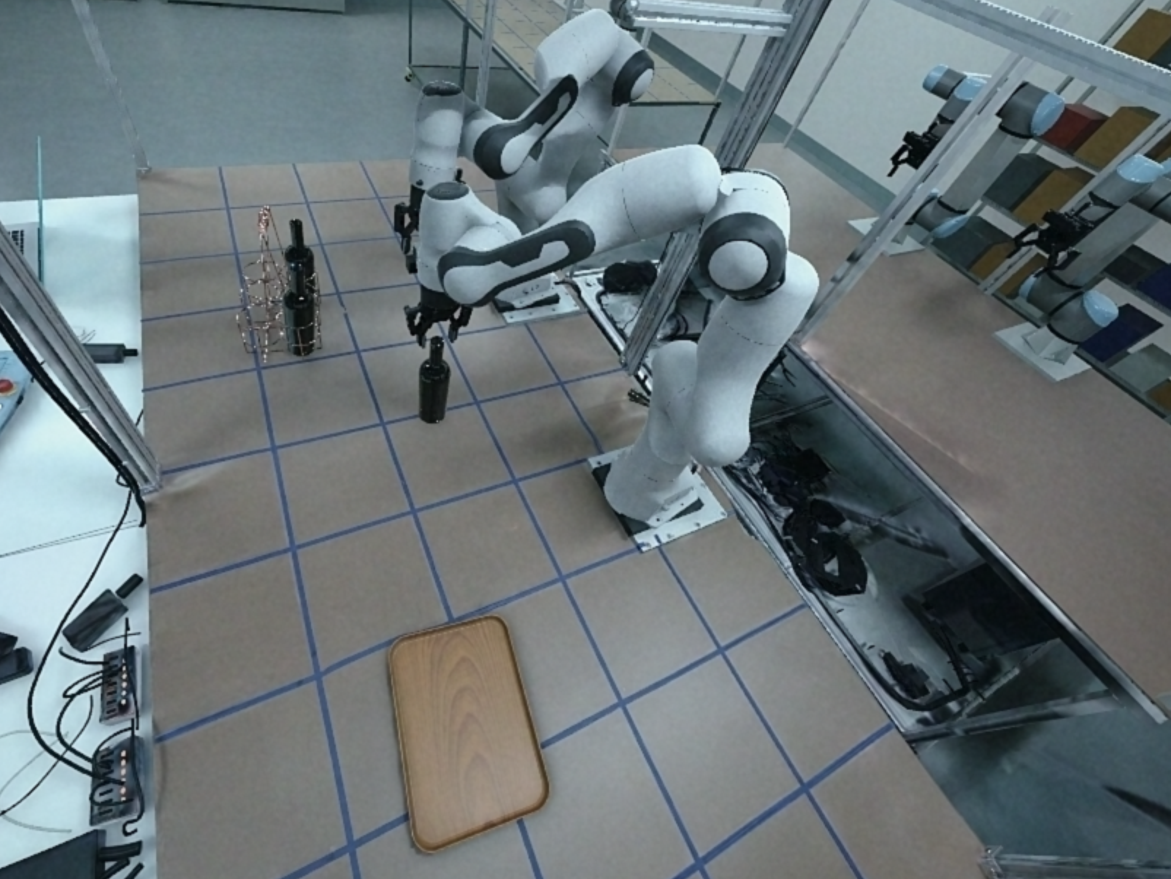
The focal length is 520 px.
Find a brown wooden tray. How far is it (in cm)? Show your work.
Location: (451, 771)
Edges: (400, 748), (531, 716)
Apparent size = sqrt((531 - 400)**2 + (748 - 716)**2) = 135 px
Physical size ~ 22.0 cm
Distance = focal length * physical size / apparent size = 520 * 22.0 / 135 = 84.7 cm
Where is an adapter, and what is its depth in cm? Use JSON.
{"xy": [100, 613], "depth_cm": 92.4}
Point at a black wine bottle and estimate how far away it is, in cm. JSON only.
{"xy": [434, 370], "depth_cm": 111.9}
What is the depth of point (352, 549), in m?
1.02
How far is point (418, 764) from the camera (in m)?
0.82
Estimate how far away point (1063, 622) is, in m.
1.21
